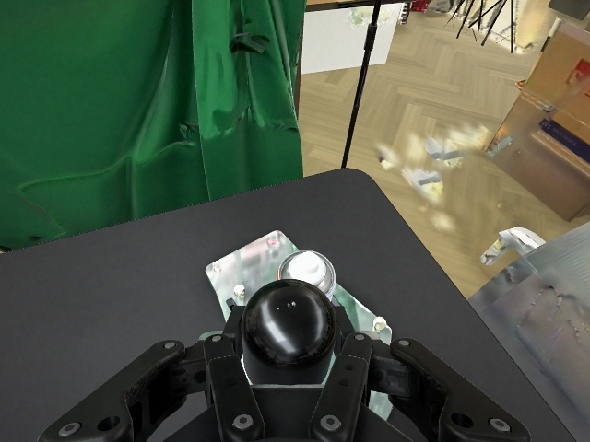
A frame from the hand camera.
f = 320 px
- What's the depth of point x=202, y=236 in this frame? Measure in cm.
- 49.5 centimeters
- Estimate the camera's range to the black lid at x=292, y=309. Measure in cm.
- 15.8 centimeters
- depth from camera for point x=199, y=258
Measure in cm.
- 47.0 centimeters
